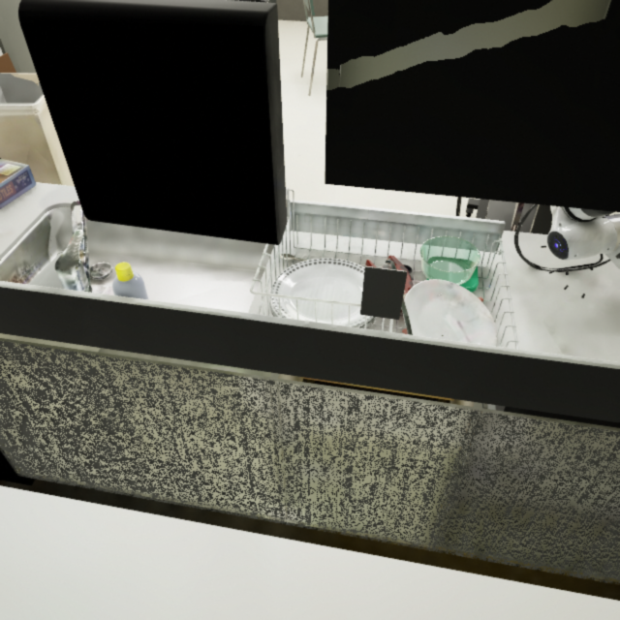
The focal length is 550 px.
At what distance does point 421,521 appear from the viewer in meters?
1.57

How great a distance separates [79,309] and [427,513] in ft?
3.47

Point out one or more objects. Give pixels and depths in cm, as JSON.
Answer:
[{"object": "green bowl", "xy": [446, 266], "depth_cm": 143.8}, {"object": "bottle", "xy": [135, 285], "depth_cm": 117.3}, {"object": "white wire dish rack", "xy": [387, 223], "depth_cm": 146.2}]

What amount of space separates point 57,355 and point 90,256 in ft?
1.62

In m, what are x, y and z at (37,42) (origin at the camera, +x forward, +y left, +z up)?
(0.801, 0.395, 0.388)

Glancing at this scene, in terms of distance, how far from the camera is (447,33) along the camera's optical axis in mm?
699

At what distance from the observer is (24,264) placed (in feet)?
5.29

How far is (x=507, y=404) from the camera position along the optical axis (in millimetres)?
1138

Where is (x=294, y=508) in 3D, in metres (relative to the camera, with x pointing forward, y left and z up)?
(1.641, 0.047, -0.588)

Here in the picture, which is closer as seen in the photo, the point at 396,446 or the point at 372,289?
the point at 372,289

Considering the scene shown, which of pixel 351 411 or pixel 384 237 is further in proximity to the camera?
pixel 384 237

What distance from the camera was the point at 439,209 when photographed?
3198mm

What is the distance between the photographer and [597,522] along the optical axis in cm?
140.7

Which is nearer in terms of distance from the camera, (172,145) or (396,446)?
(172,145)

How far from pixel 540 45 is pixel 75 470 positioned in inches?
67.34

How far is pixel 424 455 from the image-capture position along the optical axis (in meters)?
1.35

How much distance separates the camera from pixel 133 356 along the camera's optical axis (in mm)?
2216

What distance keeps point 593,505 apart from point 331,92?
1182 mm
